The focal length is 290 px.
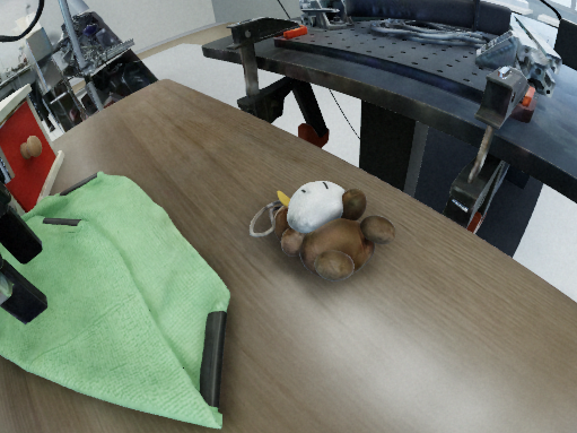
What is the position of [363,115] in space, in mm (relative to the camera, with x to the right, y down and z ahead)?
(91, -123, 339)

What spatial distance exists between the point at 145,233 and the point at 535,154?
0.271m

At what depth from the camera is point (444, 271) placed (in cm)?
14.7

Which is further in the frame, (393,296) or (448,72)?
(448,72)

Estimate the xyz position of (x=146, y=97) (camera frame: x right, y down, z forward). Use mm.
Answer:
(-215, -175, 382)

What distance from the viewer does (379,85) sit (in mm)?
217

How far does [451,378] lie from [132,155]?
317 mm

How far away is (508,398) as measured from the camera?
0.305 feet

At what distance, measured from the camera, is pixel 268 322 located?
14.2 centimetres

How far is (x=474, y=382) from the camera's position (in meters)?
0.104

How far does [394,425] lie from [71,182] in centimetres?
34.4

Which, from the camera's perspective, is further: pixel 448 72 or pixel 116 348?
pixel 448 72

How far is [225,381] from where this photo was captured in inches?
4.83

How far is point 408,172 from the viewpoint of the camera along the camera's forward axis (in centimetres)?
34.3

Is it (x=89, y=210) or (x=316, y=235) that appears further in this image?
(x=89, y=210)

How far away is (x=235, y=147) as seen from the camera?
251mm

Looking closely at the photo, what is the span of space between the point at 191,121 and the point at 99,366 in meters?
0.256

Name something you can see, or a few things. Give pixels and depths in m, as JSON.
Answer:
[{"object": "dark cylinder", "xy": [407, 22], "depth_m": 0.309}]
